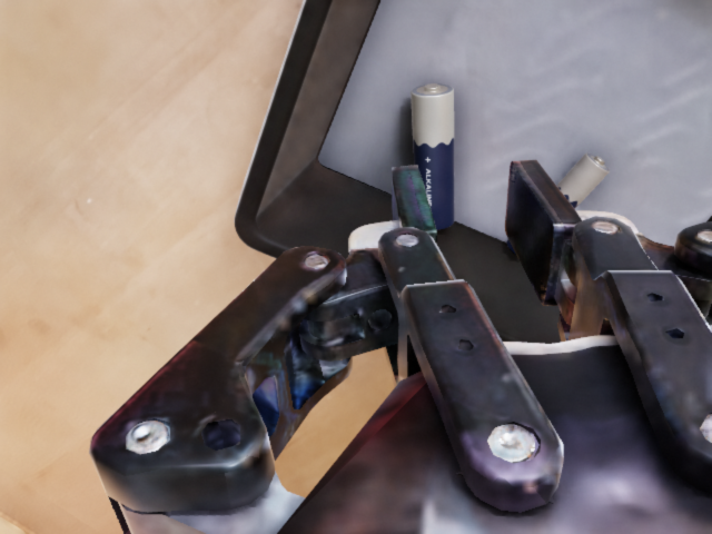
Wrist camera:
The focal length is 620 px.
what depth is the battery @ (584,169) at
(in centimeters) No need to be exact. ~21 centimeters.
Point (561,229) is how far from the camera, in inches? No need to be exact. ~5 inches.
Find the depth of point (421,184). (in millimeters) ~151 millimeters.
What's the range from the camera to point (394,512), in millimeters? ~74 millimeters.
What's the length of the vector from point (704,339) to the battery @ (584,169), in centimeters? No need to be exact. ~13 centimeters.
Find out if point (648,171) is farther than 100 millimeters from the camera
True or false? True.
